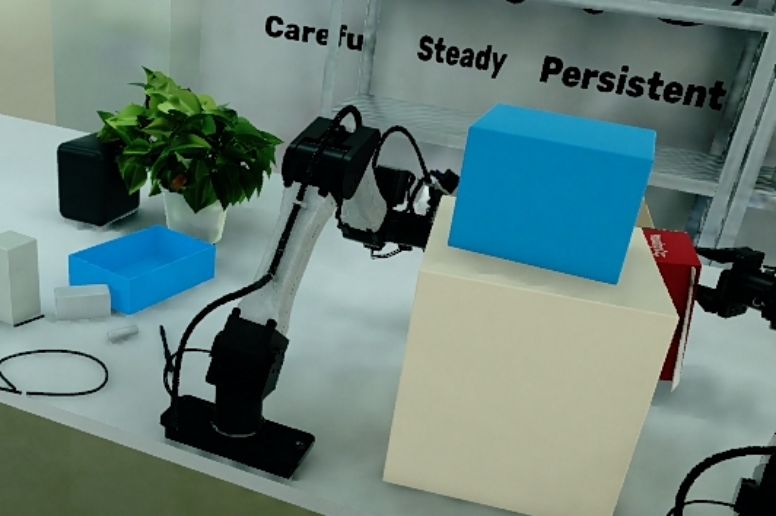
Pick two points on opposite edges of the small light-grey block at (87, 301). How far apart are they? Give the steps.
Actual size ~ 9.1 cm
Endpoints: (53, 304), (110, 300)
Size in pixels = sqrt((110 - 53)**2 + (304 - 300)**2) = 57 px
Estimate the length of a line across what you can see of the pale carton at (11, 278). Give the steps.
Actual size ~ 15.1 cm
Endpoints: (7, 230), (15, 323)
Size in pixels = sqrt((15 - 7)**2 + (323 - 230)**2) = 93 px
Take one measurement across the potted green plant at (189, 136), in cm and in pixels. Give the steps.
Actual size ~ 26.6 cm
Endpoints: (148, 193), (215, 102)
Size in pixels = sqrt((215 - 148)**2 + (193 - 102)**2) = 113 px
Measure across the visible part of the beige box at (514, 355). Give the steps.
Actual size ~ 27.8 cm
Endpoints: (408, 331), (654, 387)
Size in pixels = sqrt((654 - 408)**2 + (387 - 331)**2) = 252 px
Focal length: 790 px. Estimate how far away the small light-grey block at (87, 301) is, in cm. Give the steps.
Distance from the camera = focal length * actual size / size in pixels = 790 * 9.1 / 57 = 126.1 cm
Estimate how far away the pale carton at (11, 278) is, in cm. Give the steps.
Distance from the camera = focal length * actual size / size in pixels = 790 * 15.1 / 93 = 128.3 cm
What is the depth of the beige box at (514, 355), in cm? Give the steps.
Distance from the camera = focal length * actual size / size in pixels = 790 * 27.8 / 252 = 87.2 cm
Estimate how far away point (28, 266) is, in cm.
126.8
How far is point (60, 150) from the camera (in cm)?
164.1
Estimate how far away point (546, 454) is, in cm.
94.0
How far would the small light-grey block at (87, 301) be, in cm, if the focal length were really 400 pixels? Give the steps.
Distance from the camera = focal length * actual size / size in pixels = 400 * 9.1 / 57 = 63.9 cm
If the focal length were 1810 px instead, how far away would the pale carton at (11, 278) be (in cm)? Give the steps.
Distance from the camera = focal length * actual size / size in pixels = 1810 * 15.1 / 93 = 293.9 cm
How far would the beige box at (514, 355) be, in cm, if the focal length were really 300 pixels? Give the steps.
Distance from the camera = focal length * actual size / size in pixels = 300 * 27.8 / 252 = 33.1 cm
